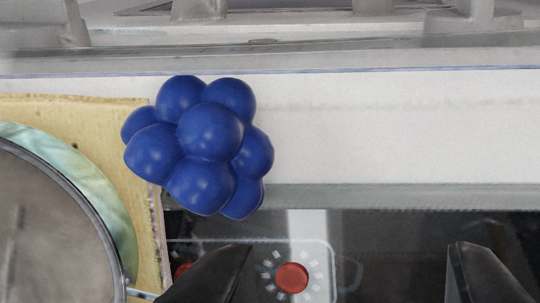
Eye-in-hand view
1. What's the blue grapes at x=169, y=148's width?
Just about 0.046 meters.
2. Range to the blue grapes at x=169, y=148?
Roughly 0.180 meters.
